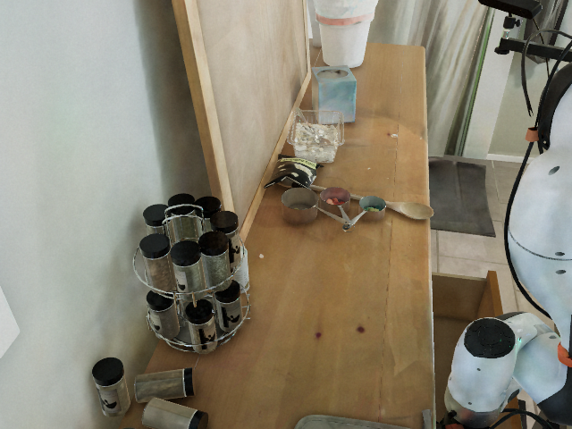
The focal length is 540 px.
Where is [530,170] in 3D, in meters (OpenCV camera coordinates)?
(0.290, -0.052, 0.641)

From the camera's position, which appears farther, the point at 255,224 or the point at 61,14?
the point at 255,224

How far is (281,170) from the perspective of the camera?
4.240 feet

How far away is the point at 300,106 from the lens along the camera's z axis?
166.0 centimetres

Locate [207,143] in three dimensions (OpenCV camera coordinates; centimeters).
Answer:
(-13.5, -12.3, 93.4)

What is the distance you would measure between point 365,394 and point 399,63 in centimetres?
137.1

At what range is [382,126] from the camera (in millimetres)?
1556

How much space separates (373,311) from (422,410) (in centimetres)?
21.6

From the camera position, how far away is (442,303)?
4.253ft

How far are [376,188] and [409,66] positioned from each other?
76.9 centimetres

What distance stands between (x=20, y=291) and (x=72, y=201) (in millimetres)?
136

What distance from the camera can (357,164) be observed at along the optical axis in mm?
1396

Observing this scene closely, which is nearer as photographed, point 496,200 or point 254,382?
point 254,382

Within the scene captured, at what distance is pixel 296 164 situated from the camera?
1.30 meters

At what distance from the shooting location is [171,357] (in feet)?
3.03

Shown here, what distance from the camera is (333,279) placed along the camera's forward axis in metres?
1.07

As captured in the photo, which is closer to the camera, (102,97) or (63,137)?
(63,137)
